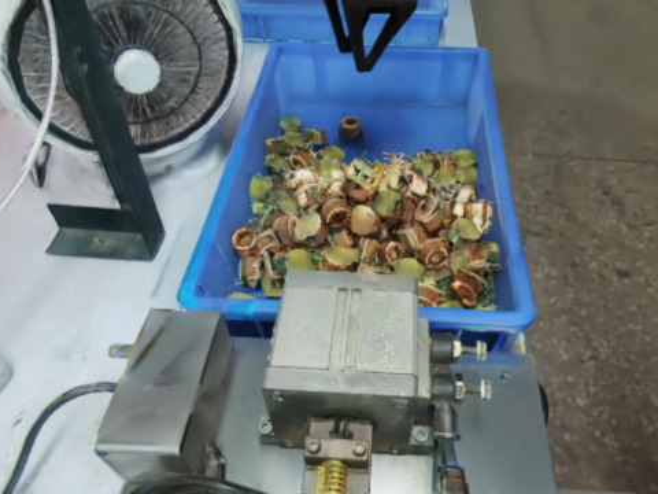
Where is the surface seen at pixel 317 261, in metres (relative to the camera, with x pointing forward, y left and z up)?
(0.485, 0.010, -0.013)

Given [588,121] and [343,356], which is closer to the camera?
[343,356]

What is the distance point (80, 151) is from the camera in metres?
0.55

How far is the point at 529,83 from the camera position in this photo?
6.901 feet

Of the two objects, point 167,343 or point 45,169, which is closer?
point 167,343

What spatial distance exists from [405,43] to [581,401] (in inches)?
35.54

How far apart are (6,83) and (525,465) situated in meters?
0.52

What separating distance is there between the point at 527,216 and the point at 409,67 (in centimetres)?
103.8

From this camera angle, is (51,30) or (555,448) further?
(555,448)

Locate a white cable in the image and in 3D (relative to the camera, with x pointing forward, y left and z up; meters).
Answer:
[50,95], at (0.379, 0.192, 0.105)

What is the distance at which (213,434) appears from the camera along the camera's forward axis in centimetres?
38.2

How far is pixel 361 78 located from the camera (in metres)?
0.72

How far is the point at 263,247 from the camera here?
494 millimetres

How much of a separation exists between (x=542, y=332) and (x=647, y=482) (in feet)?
1.30

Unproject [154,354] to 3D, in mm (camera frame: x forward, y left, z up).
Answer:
(366, 118, -73)

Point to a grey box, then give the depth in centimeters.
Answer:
[145, 445], 32.5 centimeters

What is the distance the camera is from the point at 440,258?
481 mm

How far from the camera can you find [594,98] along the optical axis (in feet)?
6.62

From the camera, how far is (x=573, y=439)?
112.1 cm
